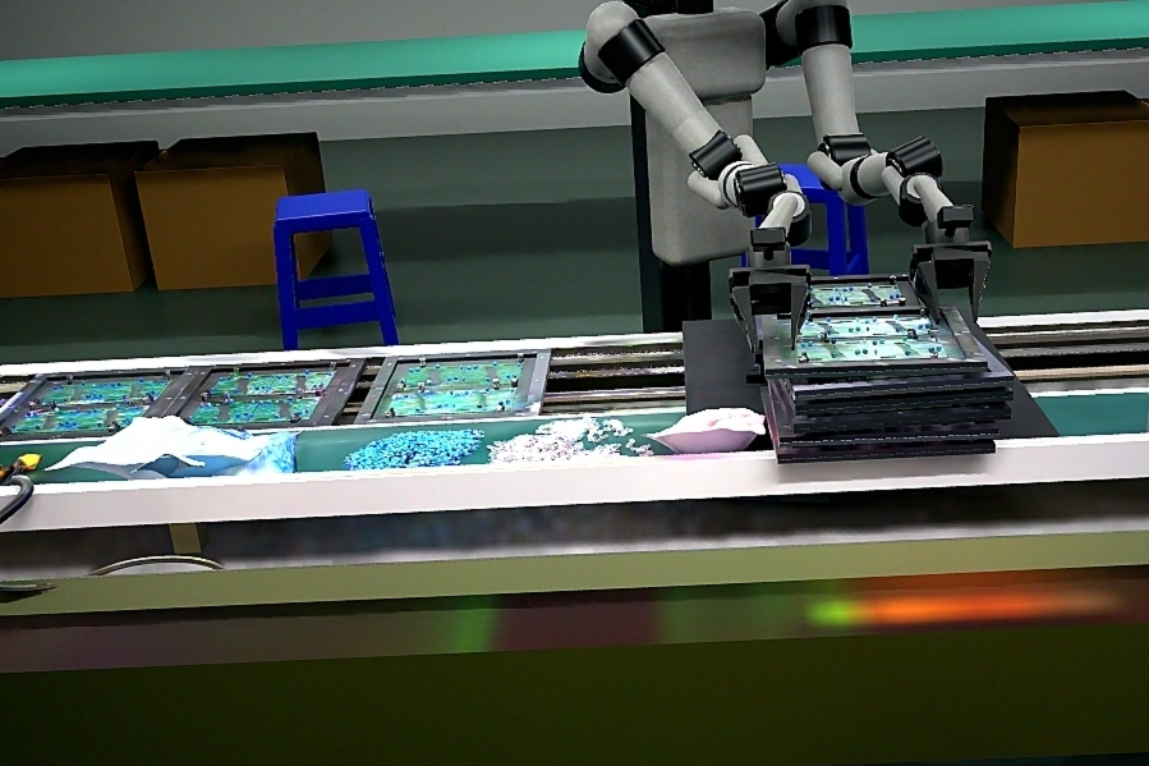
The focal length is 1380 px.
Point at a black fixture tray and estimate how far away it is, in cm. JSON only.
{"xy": [338, 390], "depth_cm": 203.5}
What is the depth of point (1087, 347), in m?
2.149
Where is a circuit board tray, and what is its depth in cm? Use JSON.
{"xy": [495, 393], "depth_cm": 200.9}
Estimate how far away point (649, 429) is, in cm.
184.5
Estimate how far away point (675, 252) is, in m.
2.330
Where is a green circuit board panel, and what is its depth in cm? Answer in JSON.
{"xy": [276, 381], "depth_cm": 209.6}
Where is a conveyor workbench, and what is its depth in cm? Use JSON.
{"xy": [570, 348], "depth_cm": 215.2}
